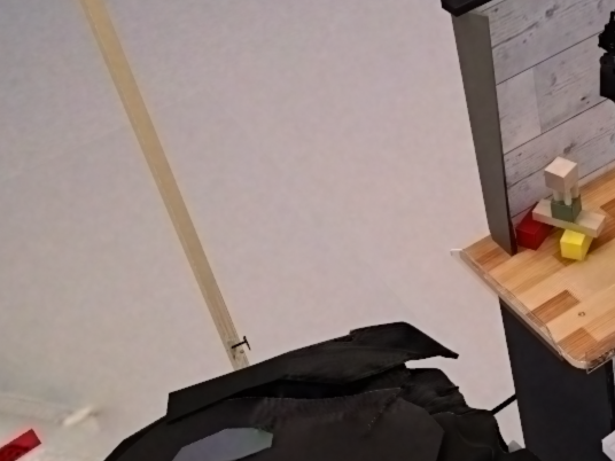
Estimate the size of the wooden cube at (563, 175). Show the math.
Actual size ≈ 4.5 cm
Endpoints: (545, 168), (577, 181)
Size in pixels = √((577 − 545)² + (181 − 168)²) = 35 px
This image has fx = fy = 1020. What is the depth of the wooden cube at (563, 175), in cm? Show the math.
Distance from the camera = focal length × actual size ÷ size in pixels = 1020 × 4.5 ÷ 35 = 131.1 cm
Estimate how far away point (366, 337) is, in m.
1.232
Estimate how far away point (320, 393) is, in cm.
119.7
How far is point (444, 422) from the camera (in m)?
1.123
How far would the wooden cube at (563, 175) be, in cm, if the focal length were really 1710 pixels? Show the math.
Distance from the camera = focal length × actual size ÷ size in pixels = 1710 × 4.5 ÷ 35 = 219.9 cm
